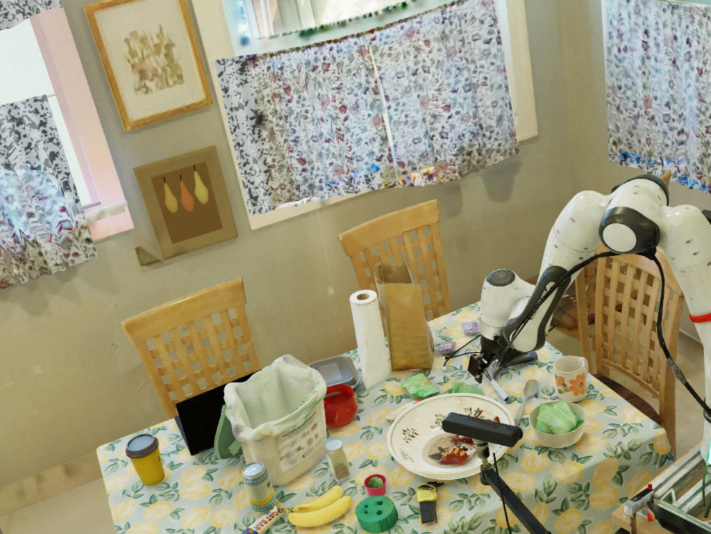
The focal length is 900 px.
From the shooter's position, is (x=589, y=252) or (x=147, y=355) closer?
(x=589, y=252)

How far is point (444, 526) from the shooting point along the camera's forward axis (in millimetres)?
2128

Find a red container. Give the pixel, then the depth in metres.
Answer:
(337, 409), 2.524 metres

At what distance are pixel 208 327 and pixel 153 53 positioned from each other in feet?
3.401

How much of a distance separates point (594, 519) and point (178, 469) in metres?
1.129

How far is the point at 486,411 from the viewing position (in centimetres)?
242.3

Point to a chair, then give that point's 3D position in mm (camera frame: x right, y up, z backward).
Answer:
(667,380), at (952, -346, -2751)

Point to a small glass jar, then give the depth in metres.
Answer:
(334, 460), 2.310 metres

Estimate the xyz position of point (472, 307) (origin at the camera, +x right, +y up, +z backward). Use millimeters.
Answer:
(392, -136, -3023)

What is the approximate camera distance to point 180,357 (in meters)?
3.070

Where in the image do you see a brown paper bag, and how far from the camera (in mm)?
(400,332), 2694 mm

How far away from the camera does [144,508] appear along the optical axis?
240.1cm

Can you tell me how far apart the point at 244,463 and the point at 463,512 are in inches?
25.87

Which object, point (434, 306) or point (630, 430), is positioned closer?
point (630, 430)

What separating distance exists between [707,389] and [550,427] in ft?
1.394

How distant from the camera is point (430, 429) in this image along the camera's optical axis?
2445 mm

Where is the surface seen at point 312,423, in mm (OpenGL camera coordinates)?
(-114, -411, -2371)

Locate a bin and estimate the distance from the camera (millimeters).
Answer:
[285,389], 2482 millimeters

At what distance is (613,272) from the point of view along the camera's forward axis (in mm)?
2914

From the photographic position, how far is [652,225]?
1824 millimetres

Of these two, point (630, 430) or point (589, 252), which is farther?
point (630, 430)

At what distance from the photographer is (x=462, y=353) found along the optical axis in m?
2.782
